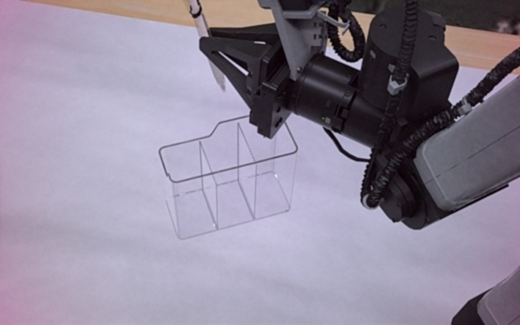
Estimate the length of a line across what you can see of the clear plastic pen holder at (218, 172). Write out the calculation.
Actual size: about 13.7 cm
Edges: (165, 190), (297, 155)
Size in pixels = sqrt((297 - 165)^2 + (190 - 155)^2) = 137 px
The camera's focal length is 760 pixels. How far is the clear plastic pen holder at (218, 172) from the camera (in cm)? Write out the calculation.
Depth = focal length * actual size / size in pixels = 760 * 13.7 / 137 = 76.0 cm
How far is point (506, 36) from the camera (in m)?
1.03
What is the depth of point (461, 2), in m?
2.06
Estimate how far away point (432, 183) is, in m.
0.55
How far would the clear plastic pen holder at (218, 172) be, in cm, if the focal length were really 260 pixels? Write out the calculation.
Depth = focal length * actual size / size in pixels = 260 * 13.7 / 137 = 26.0 cm
